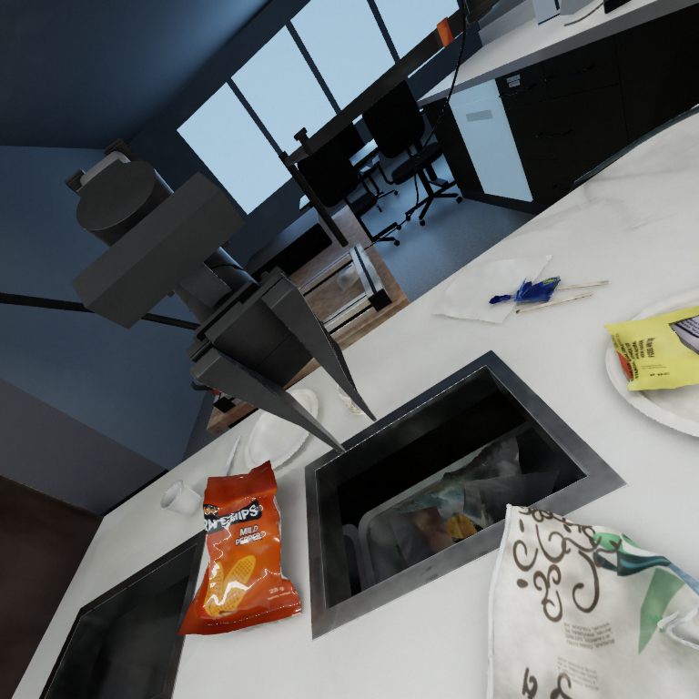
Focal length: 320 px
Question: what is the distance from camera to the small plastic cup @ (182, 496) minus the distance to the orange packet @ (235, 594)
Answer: Approx. 7.8 in

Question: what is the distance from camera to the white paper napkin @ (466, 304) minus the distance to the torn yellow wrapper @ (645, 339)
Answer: Approx. 7.8 in

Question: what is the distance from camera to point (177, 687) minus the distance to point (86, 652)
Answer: Approx. -6.3 in

